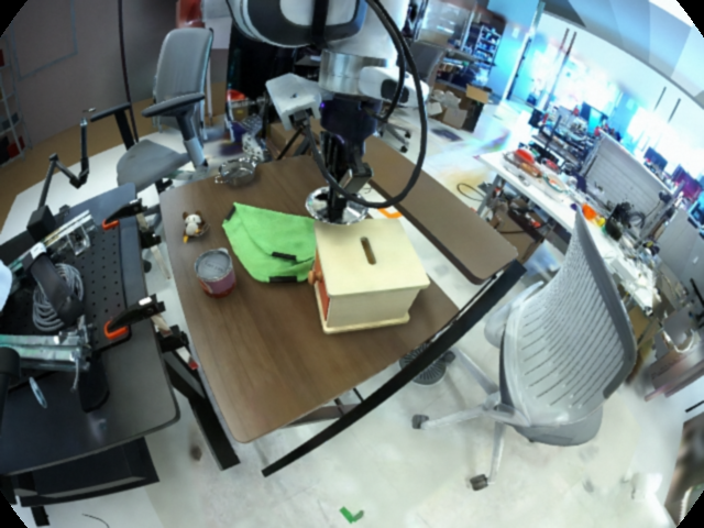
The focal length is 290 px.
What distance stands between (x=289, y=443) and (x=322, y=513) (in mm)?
291

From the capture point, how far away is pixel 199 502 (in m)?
0.669

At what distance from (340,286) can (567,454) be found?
4.876 ft

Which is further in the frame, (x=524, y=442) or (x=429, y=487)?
(x=524, y=442)

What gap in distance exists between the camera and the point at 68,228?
372 millimetres

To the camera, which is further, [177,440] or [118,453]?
[177,440]

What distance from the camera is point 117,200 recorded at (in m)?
0.512

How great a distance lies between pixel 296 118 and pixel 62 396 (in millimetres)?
498

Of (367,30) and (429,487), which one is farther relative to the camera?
(429,487)

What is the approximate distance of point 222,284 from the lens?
0.436 metres

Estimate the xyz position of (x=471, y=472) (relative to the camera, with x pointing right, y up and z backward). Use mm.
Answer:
(478, -834, -874)

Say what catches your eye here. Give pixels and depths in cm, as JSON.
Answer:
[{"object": "wooden box", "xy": [383, 281], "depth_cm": 39.8}, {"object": "green cloth", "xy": [284, 244], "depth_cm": 55.3}, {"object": "can", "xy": [223, 290], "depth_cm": 44.8}]

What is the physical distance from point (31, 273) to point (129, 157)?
1.055 meters

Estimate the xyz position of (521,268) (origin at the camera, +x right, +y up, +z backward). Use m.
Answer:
(0.297, -0.009, -0.444)

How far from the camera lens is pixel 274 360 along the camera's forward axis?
15.98 inches

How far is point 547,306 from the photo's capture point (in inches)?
25.65

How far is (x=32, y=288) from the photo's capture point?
308mm

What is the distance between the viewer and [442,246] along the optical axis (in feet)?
1.463
